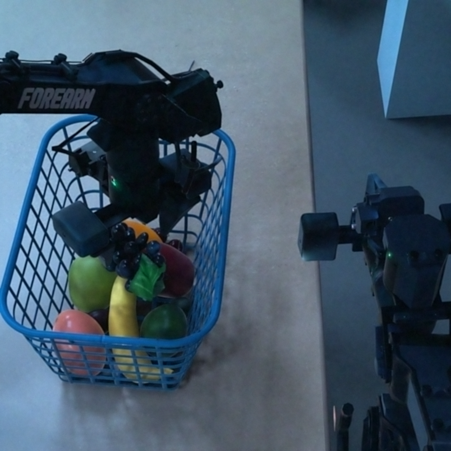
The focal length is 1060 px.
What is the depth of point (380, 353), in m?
1.02
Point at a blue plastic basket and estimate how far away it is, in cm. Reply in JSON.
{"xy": [14, 324], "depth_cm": 112.8}
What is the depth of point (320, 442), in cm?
124.5
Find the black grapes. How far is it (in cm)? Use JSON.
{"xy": [145, 266], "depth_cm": 126.6}
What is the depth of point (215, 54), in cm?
169.7
